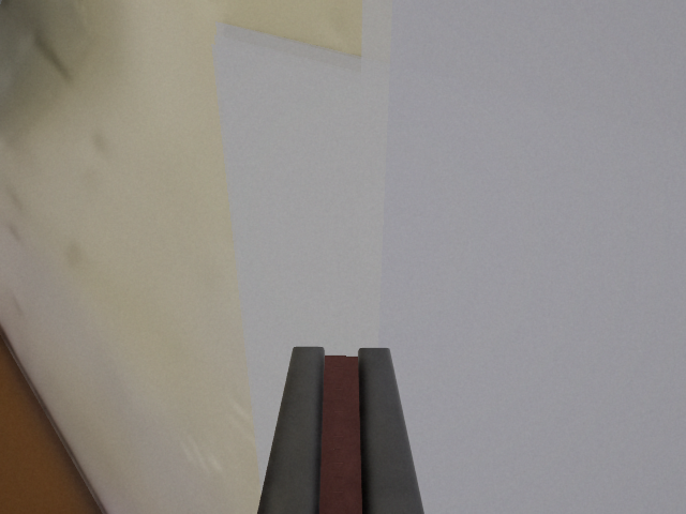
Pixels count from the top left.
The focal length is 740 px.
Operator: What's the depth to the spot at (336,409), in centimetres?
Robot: 8.9 cm
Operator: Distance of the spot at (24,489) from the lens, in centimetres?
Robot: 28.0 cm
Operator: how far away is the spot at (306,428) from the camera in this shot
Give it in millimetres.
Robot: 85 mm
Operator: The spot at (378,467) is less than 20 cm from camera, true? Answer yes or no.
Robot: yes
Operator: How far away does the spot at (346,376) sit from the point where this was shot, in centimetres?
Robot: 9.4 cm
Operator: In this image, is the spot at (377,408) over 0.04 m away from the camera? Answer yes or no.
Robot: yes
